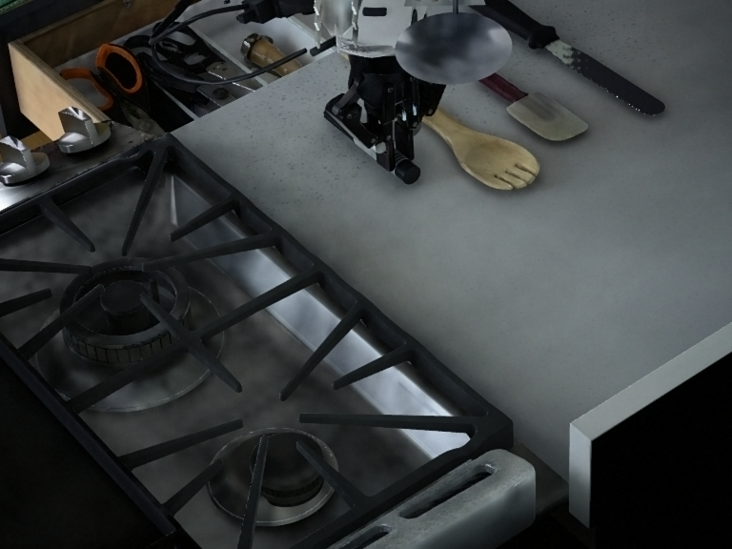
Looking at the light wooden spork near (x=473, y=149) and the silver oval disc near (x=481, y=38), what sits nearer the lens is the silver oval disc.
Along the camera's viewing axis, the range knob near (x=29, y=171) is 1.93m out.
Looking at the surface at (x=17, y=534) and the black handled spreader near (x=632, y=95), the camera sits closer to the surface at (x=17, y=534).
The distance separating the surface at (x=724, y=225) and the range knob near (x=29, y=171) is roughly 0.65m.
The scene depth at the surface at (x=104, y=340) is 1.78m.
The surface at (x=491, y=500) appears at a camera distance of 1.54m.
A string stretched from the surface at (x=17, y=534) to the black handled spreader near (x=632, y=95) would measure 0.79m.
From the viewpoint of this photo, the surface at (x=454, y=99) is 2.03m away.
